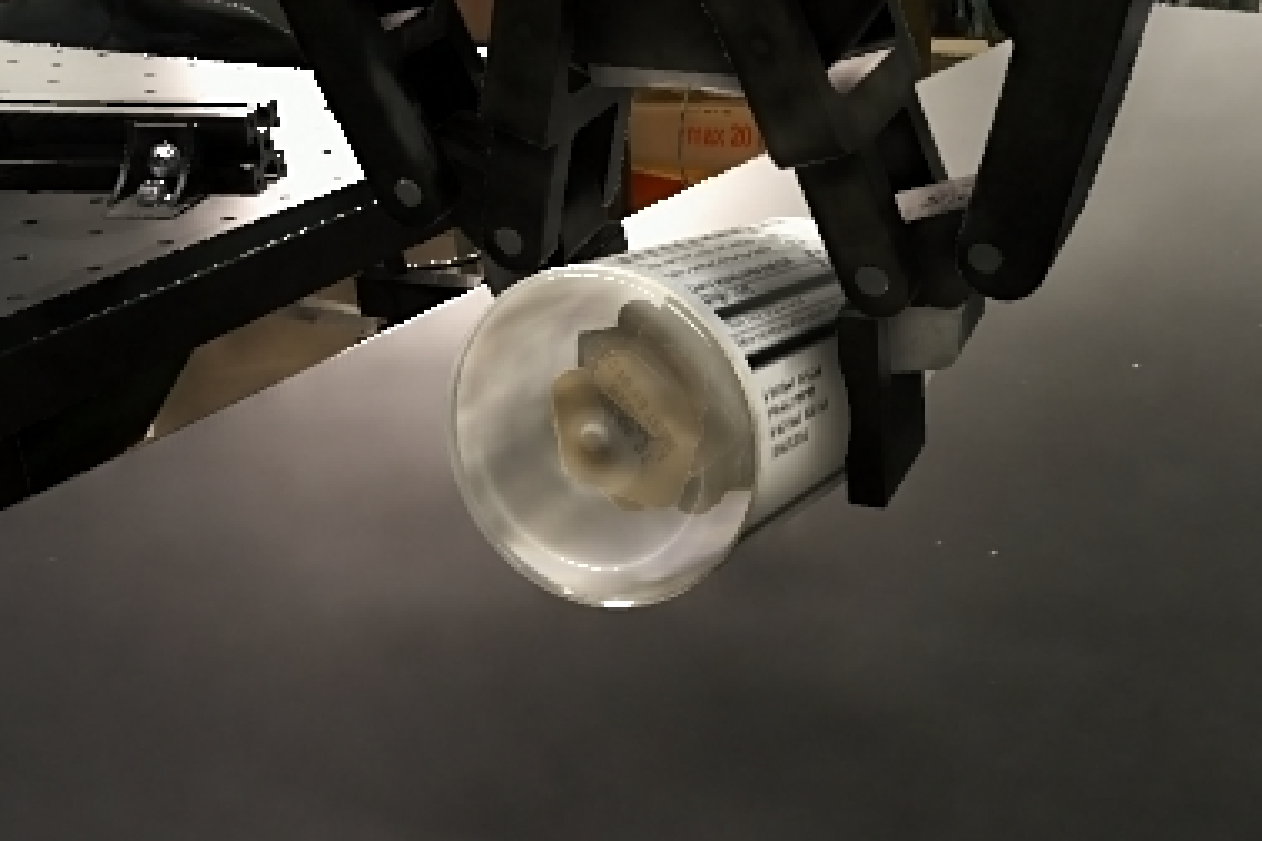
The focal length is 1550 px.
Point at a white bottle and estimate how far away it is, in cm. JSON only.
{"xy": [706, 418], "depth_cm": 21.1}
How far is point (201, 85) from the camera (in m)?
0.75
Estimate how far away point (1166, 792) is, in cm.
26.9
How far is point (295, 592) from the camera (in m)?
0.33
